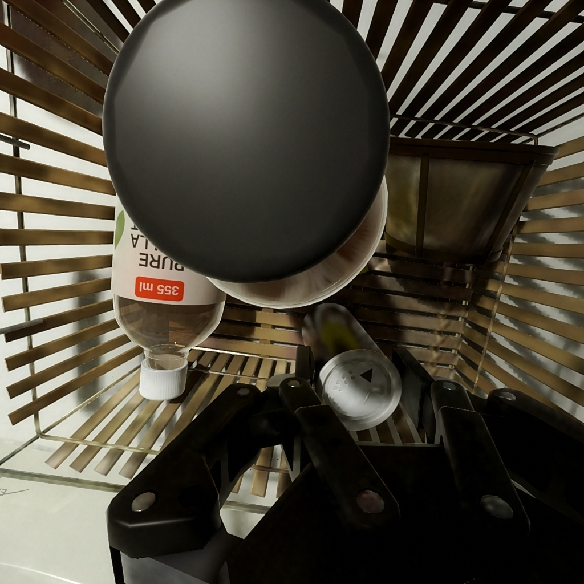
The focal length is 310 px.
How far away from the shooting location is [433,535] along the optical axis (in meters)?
0.063

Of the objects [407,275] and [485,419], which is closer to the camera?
[485,419]

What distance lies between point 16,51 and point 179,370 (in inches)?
6.62

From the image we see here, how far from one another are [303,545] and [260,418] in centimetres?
5.0

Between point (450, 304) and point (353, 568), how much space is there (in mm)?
203

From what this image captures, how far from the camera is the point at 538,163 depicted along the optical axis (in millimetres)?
130

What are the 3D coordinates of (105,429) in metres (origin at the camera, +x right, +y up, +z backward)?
(-0.113, -0.084, -0.187)

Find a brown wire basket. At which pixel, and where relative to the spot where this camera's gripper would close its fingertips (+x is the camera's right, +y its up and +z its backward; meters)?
(6, 126), offset (-0.153, 0.108, 0.033)

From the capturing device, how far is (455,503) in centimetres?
7.0

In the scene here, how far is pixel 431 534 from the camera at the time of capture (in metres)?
0.063

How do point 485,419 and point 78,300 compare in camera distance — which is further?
point 78,300

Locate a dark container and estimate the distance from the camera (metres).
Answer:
[466,224], 0.145 metres

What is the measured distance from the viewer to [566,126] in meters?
0.206

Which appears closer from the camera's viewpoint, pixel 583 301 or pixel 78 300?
pixel 583 301

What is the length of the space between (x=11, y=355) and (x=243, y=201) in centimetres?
32.3

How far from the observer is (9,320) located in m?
0.246

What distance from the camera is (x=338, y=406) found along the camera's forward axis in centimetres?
14.7

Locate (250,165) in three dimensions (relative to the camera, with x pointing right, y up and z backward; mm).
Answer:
(-4, 12, -29)

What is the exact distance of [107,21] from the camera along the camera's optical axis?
15.3cm
